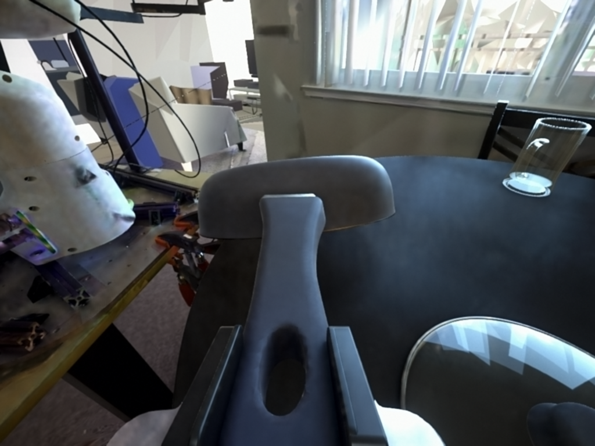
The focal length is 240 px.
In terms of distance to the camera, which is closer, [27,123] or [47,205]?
[27,123]

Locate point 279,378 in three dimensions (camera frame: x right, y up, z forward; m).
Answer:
(-0.020, -0.175, 0.273)

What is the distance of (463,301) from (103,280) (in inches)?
21.66

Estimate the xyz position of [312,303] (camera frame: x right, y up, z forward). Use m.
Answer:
(0.006, -0.032, 0.096)

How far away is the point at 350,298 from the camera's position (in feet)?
1.171

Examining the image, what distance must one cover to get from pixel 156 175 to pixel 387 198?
0.707 meters

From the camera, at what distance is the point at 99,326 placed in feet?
1.120

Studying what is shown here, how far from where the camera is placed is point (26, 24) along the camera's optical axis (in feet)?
0.944

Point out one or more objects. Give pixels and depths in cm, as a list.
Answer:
- clear glass mug (563, 137): 50.0 cm
- frying pan (278, 215): 16.6 cm

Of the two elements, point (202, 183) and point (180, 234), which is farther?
point (202, 183)

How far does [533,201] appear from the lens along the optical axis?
560mm

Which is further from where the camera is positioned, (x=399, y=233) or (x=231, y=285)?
(x=399, y=233)

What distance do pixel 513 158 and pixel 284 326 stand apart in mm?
1094

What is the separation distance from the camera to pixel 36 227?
0.355 metres

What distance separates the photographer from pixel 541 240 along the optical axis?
0.451 meters

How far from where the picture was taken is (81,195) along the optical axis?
14.68 inches

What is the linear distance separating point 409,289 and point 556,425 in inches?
7.42

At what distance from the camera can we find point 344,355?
6.4 centimetres
